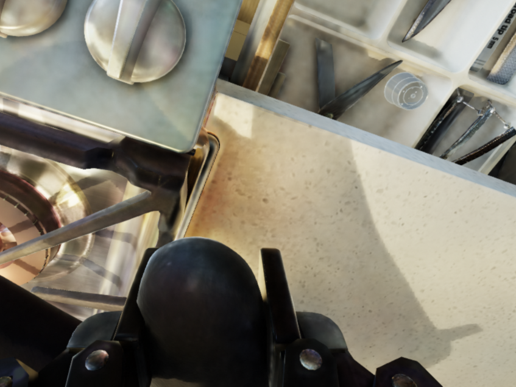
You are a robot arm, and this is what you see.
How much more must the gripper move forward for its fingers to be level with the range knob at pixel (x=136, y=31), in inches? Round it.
3 inches
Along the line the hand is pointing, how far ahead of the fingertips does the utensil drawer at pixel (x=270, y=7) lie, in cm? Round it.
20 centimetres
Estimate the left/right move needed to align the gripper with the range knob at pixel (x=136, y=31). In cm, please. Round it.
4 centimetres left
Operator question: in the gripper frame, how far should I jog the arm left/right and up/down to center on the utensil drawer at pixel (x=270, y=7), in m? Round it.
0.04 metres right; 0.09 metres up
